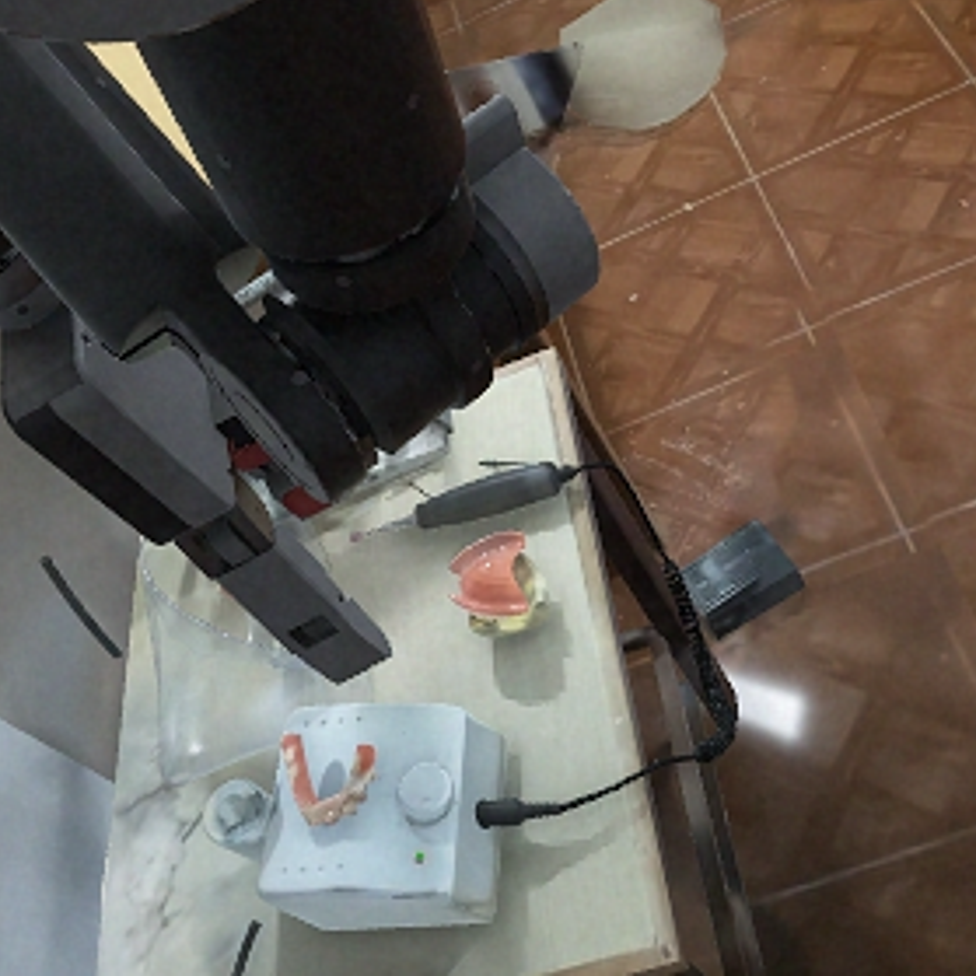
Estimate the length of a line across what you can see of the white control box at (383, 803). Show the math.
True span ≈ 12.9 cm
Edge pixels: (373, 927), (392, 703)
Apparent span = sqrt((392 - 373)^2 + (927 - 703)^2) = 225 px
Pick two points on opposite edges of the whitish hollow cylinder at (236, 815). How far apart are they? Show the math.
True span ≈ 4.0 cm
Edge pixels: (230, 849), (243, 780)
Apparent span = sqrt((243 - 230)^2 + (849 - 780)^2) = 70 px
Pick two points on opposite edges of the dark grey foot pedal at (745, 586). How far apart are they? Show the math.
True span ≈ 9.8 cm
Edge pixels: (717, 543), (762, 611)
Apparent span = sqrt((762 - 717)^2 + (611 - 543)^2) = 82 px
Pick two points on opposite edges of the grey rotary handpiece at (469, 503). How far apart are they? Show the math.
True span ≈ 15.2 cm
Edge pixels: (386, 531), (576, 468)
Apparent span = sqrt((576 - 386)^2 + (531 - 468)^2) = 200 px
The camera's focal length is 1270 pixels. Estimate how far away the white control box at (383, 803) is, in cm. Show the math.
Distance = focal length * true span / apparent span = 1270 * 12.9 / 225 = 72.8 cm
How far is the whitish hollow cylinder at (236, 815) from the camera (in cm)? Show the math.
Distance = focal length * true span / apparent span = 1270 * 4.0 / 70 = 72.6 cm
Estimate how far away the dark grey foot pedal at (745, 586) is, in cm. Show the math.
Distance = focal length * true span / apparent span = 1270 * 9.8 / 82 = 151.8 cm
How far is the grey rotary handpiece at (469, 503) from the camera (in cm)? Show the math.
Distance = focal length * true span / apparent span = 1270 * 15.2 / 200 = 96.5 cm
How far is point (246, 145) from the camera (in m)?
0.356
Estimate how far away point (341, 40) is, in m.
0.337
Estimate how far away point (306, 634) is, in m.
0.680
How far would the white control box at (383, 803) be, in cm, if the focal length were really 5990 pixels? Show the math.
Distance = focal length * true span / apparent span = 5990 * 12.9 / 225 = 343.4 cm
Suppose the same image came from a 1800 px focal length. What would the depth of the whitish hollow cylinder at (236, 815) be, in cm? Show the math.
Distance = focal length * true span / apparent span = 1800 * 4.0 / 70 = 102.9 cm
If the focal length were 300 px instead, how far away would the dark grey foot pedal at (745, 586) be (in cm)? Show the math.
Distance = focal length * true span / apparent span = 300 * 9.8 / 82 = 35.9 cm
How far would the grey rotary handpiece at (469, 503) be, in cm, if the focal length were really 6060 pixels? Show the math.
Distance = focal length * true span / apparent span = 6060 * 15.2 / 200 = 460.6 cm
